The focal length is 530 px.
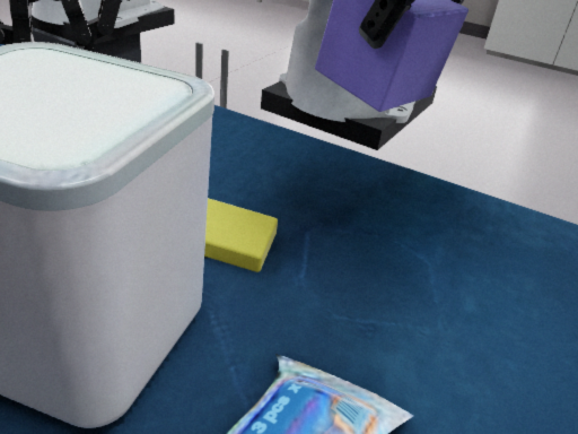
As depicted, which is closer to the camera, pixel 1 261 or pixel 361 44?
pixel 1 261

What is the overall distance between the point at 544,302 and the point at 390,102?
21.0 cm

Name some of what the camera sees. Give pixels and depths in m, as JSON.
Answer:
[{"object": "purple cube", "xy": [411, 45], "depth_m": 0.361}]

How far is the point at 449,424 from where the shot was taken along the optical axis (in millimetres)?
329

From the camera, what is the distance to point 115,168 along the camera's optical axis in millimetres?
216

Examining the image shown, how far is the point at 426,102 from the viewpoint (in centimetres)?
74.8

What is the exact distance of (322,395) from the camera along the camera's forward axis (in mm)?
310

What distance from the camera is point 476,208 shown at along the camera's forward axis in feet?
1.79

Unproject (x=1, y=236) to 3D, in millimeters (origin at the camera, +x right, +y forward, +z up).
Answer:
(-120, 221, -8)

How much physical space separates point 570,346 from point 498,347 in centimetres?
5.8

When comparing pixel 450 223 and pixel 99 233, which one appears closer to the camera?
pixel 99 233

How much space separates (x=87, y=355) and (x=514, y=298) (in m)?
0.33

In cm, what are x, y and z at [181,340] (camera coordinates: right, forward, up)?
(-7.3, 36.1, -8.4)

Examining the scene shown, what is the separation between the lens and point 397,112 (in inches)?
26.01

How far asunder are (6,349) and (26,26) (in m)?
0.26

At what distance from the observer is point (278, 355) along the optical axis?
1.140ft

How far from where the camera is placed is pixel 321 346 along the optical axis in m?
0.37

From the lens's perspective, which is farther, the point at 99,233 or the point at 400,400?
the point at 400,400
